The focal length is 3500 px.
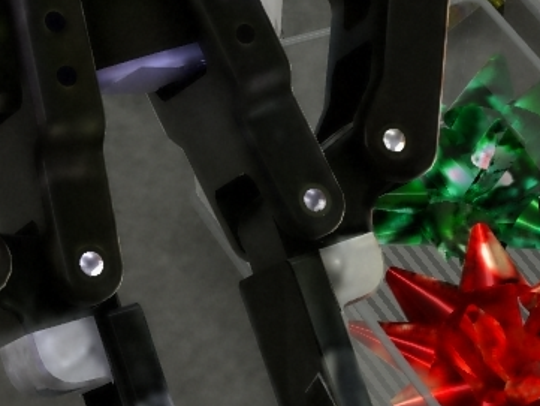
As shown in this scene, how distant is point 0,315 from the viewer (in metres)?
0.574

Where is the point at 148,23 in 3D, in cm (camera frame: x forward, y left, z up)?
(58.6, 2.0, 3.0)

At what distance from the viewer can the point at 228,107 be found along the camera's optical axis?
1.925 ft

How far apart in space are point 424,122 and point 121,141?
0.217 m

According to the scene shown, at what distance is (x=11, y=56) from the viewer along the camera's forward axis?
1.891 feet

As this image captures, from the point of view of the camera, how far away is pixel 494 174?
0.779 meters

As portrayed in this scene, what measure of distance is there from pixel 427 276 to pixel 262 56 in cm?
16.6

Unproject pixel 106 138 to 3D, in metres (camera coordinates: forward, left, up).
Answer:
(0.808, 0.038, 0.015)

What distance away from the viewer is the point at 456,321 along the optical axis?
2.442ft

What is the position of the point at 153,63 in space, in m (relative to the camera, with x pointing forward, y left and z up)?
(0.586, 0.019, 0.023)

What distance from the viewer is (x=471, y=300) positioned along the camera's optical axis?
29.25 inches

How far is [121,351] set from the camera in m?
0.573

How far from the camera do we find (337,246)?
59.4 centimetres

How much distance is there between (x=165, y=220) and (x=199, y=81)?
0.196 meters

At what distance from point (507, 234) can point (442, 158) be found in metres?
0.023

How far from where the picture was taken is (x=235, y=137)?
1.932 ft
